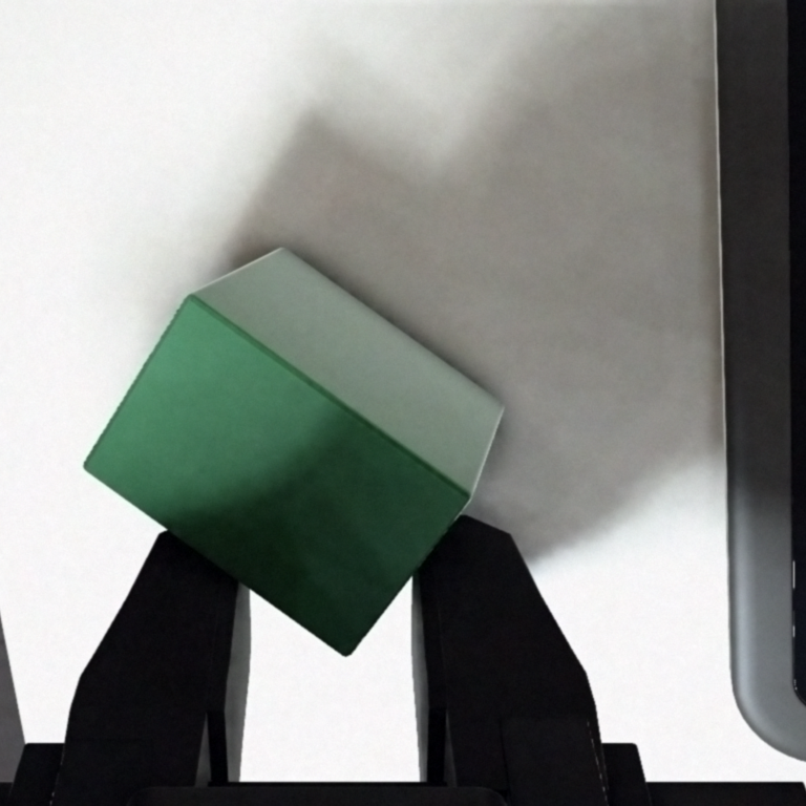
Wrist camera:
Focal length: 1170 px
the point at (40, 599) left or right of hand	left
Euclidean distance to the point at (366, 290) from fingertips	4.3cm
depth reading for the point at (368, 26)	15.2cm
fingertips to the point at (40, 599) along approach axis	2.5cm
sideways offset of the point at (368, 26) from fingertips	0.4cm right
